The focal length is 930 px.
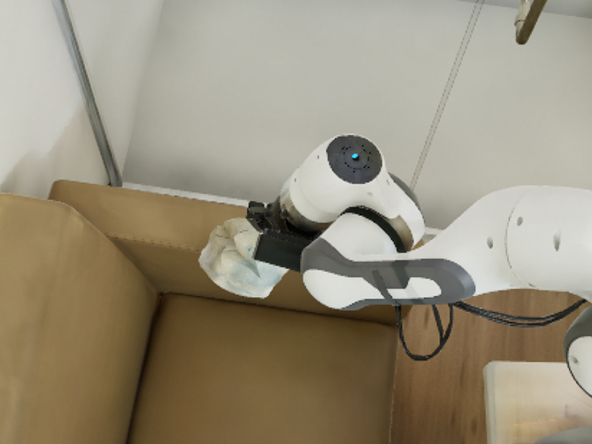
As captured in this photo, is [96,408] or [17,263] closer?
[17,263]

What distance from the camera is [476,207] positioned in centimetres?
102.3

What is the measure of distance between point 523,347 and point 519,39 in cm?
103.4

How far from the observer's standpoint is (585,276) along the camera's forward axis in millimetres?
916

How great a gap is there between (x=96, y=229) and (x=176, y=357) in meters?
0.353

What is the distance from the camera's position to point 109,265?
1661 mm

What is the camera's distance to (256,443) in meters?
1.773

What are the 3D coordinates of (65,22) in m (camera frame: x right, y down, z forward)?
(-0.442, -0.383, 1.775)

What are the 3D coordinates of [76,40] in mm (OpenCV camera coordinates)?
(-438, -361, 1848)

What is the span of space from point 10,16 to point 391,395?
1.007 m

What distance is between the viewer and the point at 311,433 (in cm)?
178.7

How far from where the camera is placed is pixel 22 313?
4.779ft

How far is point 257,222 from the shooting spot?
1.372 metres

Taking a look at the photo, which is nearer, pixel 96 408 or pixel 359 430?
pixel 96 408

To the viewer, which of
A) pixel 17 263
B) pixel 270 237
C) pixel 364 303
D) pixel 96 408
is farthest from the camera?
pixel 96 408

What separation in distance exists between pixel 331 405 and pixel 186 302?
36.8 centimetres

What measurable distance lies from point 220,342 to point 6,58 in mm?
700

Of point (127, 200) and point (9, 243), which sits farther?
point (127, 200)

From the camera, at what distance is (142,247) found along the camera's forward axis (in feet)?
5.621

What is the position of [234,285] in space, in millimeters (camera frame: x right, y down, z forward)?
(-99, 103, 1503)

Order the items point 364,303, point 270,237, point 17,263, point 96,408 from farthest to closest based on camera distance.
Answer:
point 96,408 → point 17,263 → point 270,237 → point 364,303

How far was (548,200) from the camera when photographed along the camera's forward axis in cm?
95.0

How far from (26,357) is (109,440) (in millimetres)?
310
